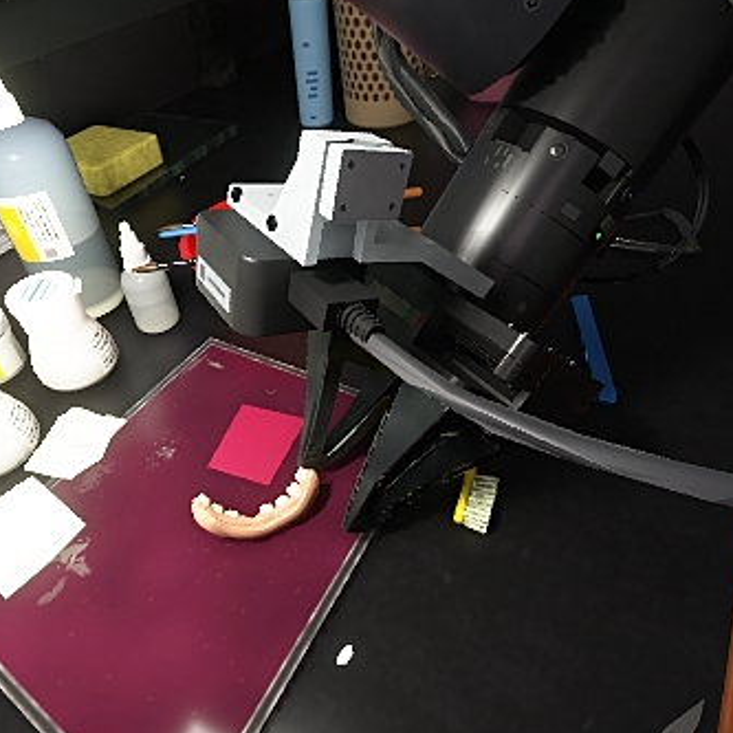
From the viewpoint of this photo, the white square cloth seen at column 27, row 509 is 9.0in away.
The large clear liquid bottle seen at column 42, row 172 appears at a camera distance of 11.8in.
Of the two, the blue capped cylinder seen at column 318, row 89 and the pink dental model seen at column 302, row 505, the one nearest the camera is the pink dental model.
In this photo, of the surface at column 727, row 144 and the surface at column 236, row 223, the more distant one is the surface at column 727, row 144.
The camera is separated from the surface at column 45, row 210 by 12.1in.
